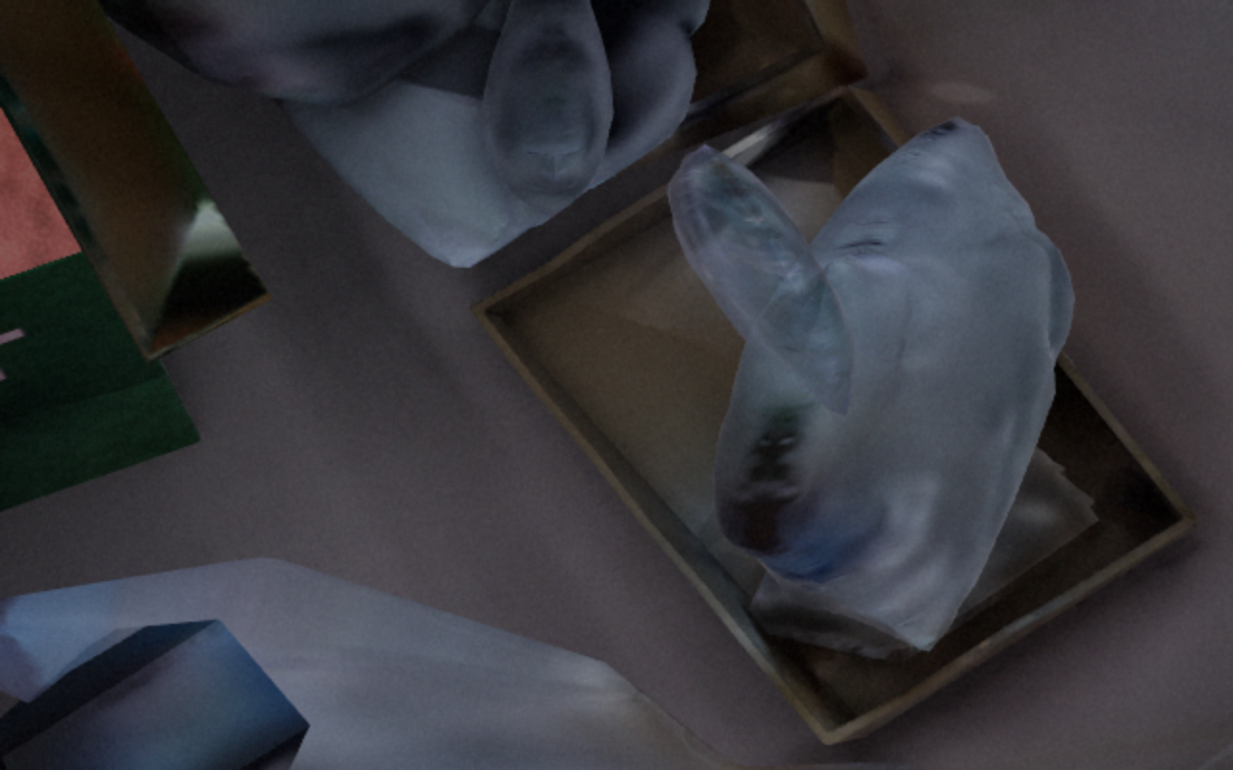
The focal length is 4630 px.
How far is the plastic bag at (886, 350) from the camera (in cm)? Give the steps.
Physical size ≈ 17.5 cm
Edges: (861, 179), (930, 648)
Size in pixels = √((930 − 861)² + (648 − 179)²) = 474 px
Depth = focal length × physical size ÷ size in pixels = 4630 × 17.5 ÷ 474 = 170.9 cm
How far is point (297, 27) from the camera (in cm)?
171.0
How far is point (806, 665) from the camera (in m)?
1.747
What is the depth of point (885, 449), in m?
1.651
